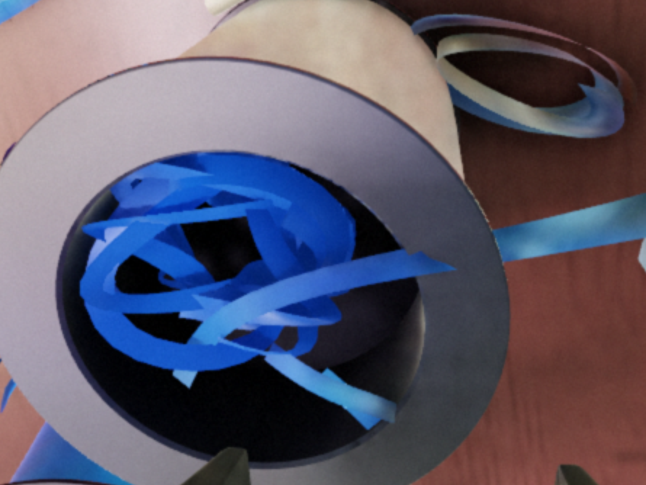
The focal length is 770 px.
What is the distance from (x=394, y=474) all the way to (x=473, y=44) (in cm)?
10.7

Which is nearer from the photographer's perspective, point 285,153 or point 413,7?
point 285,153

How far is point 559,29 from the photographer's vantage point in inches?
7.87

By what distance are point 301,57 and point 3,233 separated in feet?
0.180

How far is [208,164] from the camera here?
0.124 m

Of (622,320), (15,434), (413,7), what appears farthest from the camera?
(15,434)

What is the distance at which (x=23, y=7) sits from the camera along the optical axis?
0.214 meters

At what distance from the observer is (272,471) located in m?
0.140

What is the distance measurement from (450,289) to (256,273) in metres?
0.038

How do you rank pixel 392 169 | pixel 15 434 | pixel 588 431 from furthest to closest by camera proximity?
pixel 15 434 → pixel 588 431 → pixel 392 169

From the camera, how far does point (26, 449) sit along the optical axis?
0.290 metres

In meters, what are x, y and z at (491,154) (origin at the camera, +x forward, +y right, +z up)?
(0.217, 0.048, 0.025)

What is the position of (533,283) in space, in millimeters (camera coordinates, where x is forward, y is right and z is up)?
(233, 65, -13)

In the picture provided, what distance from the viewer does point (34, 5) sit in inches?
8.49

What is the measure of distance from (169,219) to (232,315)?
0.061 feet

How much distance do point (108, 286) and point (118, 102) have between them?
34mm

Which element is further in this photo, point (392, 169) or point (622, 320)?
point (622, 320)

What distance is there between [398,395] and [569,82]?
113mm

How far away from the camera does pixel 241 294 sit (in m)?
0.137

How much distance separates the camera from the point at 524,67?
20.5 cm

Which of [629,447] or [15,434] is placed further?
[15,434]

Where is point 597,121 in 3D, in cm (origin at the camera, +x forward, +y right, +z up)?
(19.8, 7.1, 3.1)

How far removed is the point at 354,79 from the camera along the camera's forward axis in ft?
0.428
